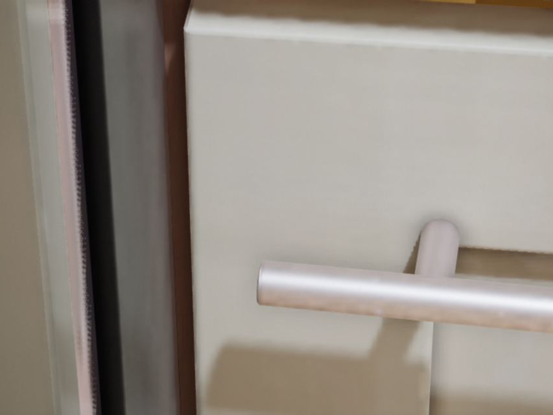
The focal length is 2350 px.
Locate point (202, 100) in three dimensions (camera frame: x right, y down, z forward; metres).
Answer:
(-0.017, -0.024, 0.538)

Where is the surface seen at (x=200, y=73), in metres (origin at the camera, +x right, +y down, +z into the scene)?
(-0.017, -0.030, 0.534)

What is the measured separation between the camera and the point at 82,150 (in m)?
0.492

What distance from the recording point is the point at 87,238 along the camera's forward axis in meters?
0.499

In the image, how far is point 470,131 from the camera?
53.1 centimetres

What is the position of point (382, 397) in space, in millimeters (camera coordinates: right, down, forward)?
(26, 47, 584)

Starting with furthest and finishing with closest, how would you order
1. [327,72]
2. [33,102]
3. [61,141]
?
[327,72] → [61,141] → [33,102]

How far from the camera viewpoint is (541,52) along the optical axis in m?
0.515

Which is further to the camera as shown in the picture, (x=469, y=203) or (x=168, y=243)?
(x=168, y=243)

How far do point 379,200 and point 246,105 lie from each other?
3.9 centimetres

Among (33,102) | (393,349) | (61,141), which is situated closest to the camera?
(33,102)

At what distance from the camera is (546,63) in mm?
517

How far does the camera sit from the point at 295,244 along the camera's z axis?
0.559m

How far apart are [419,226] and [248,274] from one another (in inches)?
1.79

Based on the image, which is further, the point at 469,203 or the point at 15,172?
the point at 469,203

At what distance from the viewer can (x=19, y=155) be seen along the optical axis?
44.2cm

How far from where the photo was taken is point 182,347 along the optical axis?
608 mm

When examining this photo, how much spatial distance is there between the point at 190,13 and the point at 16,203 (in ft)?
0.319

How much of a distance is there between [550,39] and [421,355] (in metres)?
0.096

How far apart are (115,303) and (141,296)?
1.19 inches

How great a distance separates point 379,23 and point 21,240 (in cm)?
11.1

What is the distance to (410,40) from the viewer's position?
0.520m

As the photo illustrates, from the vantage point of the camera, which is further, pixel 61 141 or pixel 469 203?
pixel 469 203
